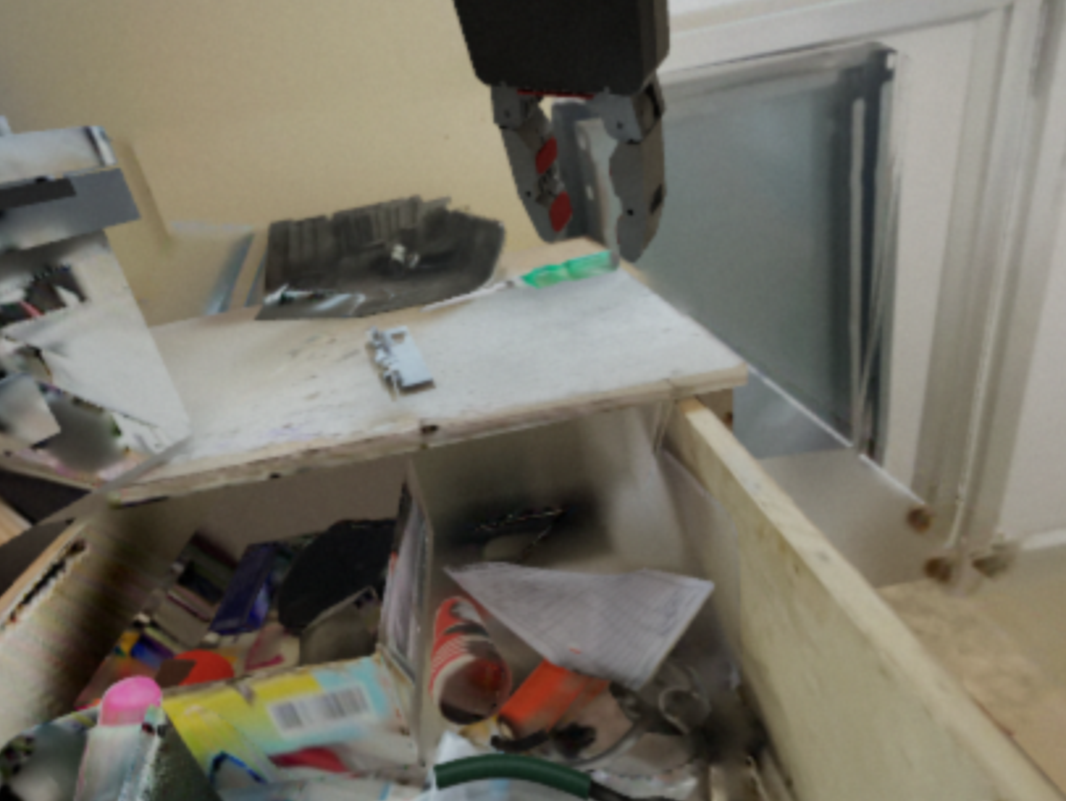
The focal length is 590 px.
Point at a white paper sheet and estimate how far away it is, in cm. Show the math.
Pixel: (649, 623)
Edge pixels: (470, 595), (679, 637)
Span in the image = sqrt((679 - 470)^2 + (637 - 595)^2) = 213 px
Actual span: about 14.1 cm
Distance = focal length * actual span / span in the image = 590 * 14.1 / 213 = 39.1 cm
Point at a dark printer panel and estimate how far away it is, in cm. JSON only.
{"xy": [353, 271], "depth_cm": 76.6}
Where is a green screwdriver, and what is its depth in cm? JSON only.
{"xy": [592, 261], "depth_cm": 58.5}
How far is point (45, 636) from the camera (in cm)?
32.2
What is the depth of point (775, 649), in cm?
27.7
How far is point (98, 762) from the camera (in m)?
0.262
